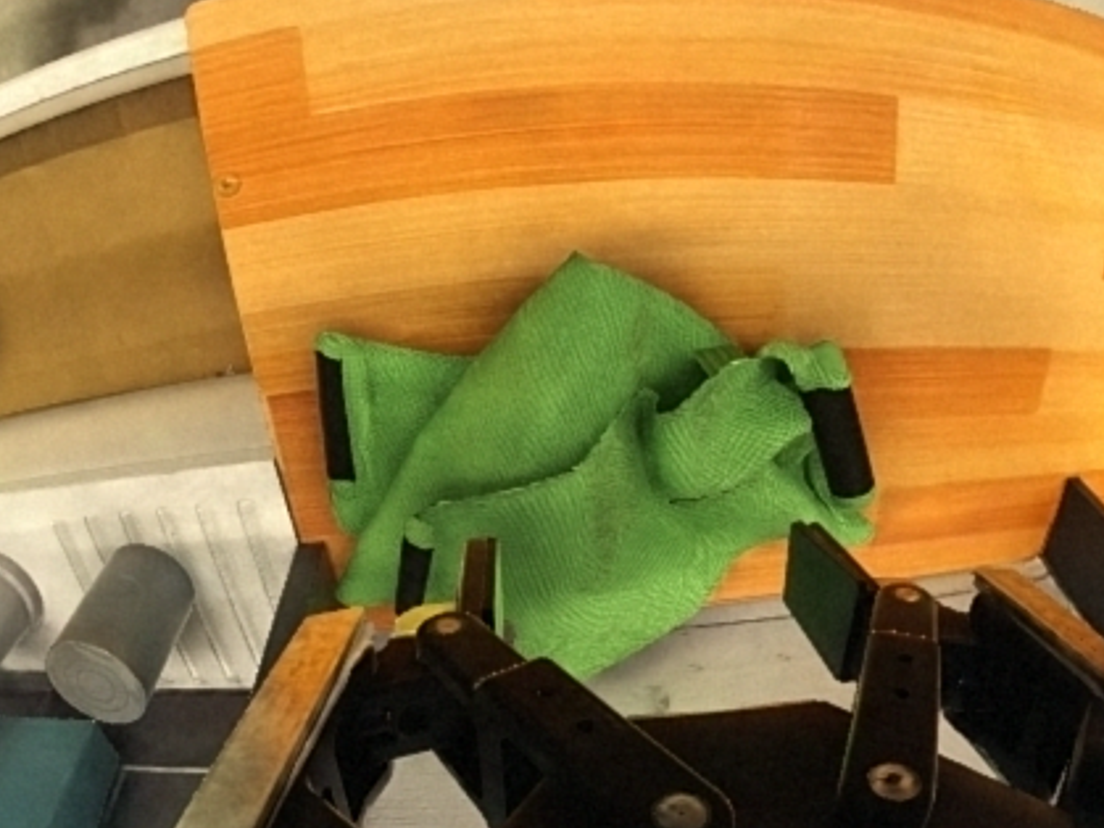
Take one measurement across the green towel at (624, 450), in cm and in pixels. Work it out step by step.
Real span ~ 17.6 cm
Edges: (357, 537), (851, 378)
Apparent span = sqrt((851 - 357)**2 + (537 - 378)**2) = 519 px
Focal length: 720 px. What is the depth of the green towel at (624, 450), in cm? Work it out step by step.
Depth = focal length * real span / apparent span = 720 * 17.6 / 519 = 24.4 cm
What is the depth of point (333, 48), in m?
0.177
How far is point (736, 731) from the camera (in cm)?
9.2
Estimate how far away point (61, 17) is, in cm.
56.2
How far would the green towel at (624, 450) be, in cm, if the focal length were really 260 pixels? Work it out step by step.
Depth = focal length * real span / apparent span = 260 * 17.6 / 519 = 8.8 cm
